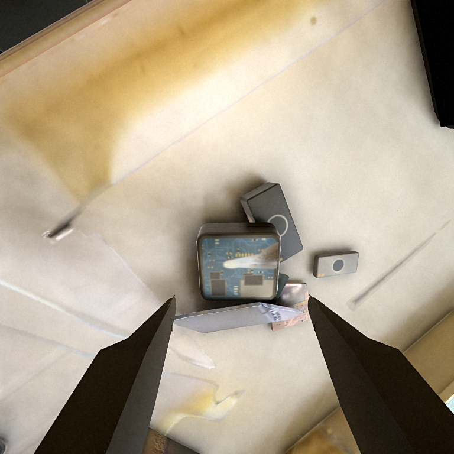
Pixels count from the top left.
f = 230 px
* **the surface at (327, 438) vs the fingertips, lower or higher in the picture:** Lower
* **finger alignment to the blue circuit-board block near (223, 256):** Left 8 mm, up 10 mm
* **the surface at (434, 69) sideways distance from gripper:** Right 116 mm
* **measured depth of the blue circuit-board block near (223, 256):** 111 mm
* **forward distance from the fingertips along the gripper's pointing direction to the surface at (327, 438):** 35 mm
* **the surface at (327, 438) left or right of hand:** Right
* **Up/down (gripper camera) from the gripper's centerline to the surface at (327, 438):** Down
